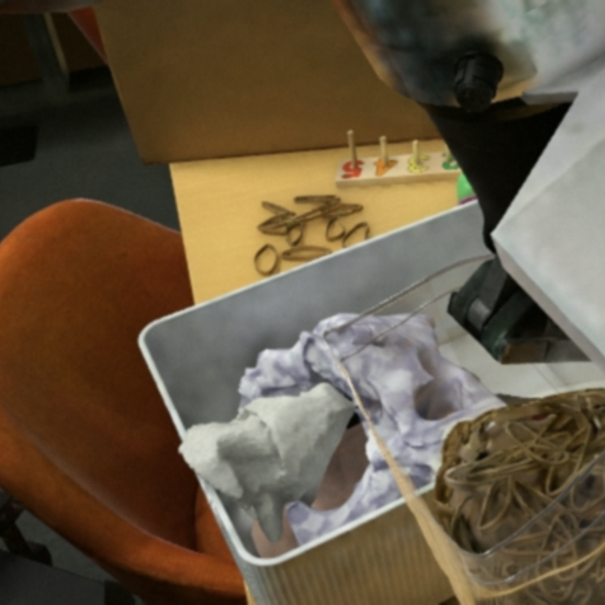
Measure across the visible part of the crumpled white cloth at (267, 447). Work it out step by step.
True span ≈ 10.9 cm
Edge pixels: (225, 494), (327, 382)
Apparent span = √((327 - 225)² + (494 - 382)²) = 151 px
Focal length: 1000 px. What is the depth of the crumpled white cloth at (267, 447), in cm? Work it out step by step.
Depth = focal length × true span / apparent span = 1000 × 10.9 / 151 = 72.2 cm
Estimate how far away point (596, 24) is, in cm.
22.7
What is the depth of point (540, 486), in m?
0.468
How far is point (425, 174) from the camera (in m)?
1.282
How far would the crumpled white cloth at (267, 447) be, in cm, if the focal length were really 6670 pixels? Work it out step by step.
Depth = focal length × true span / apparent span = 6670 × 10.9 / 151 = 481.5 cm
